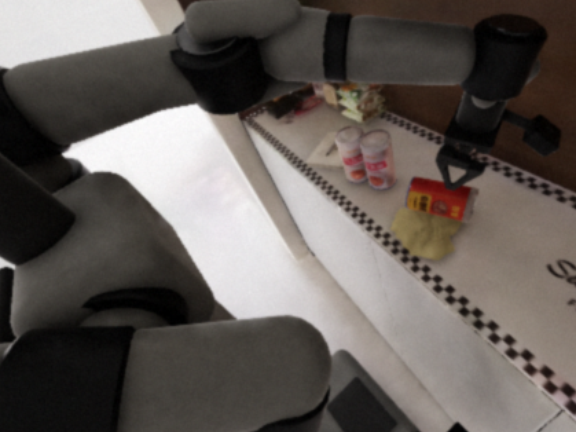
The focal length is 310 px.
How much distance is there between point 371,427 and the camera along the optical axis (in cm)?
96.1

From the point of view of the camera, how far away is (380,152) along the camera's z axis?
0.628m

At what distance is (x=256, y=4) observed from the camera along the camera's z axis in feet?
0.994

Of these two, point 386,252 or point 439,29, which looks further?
point 386,252

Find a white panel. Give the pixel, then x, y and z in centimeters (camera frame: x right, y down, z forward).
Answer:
[415, 314], at (29.0, 21.8, 65.1)

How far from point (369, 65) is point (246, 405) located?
1.024 feet

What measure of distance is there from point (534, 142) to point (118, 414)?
51.2 centimetres

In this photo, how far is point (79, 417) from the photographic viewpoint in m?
0.185

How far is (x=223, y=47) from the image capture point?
1.015 feet

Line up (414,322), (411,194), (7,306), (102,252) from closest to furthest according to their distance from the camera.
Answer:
(102,252), (7,306), (411,194), (414,322)

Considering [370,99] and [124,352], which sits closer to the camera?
[124,352]

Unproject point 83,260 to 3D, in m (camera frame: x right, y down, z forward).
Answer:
(-0.148, 0.034, 0.258)

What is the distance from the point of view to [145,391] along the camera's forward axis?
7.89 inches

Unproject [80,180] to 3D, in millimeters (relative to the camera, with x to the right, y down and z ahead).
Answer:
(-210, -36, 365)

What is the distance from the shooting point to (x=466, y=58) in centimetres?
27.9

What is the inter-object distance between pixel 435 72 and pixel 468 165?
174 millimetres

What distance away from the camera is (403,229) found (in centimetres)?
58.9

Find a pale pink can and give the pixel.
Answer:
(380, 175)

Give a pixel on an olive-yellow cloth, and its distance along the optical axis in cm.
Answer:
[415,233], 56.6 cm

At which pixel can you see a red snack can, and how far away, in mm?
(425, 190), 552 mm

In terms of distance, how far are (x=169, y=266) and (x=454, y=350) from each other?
0.551 meters
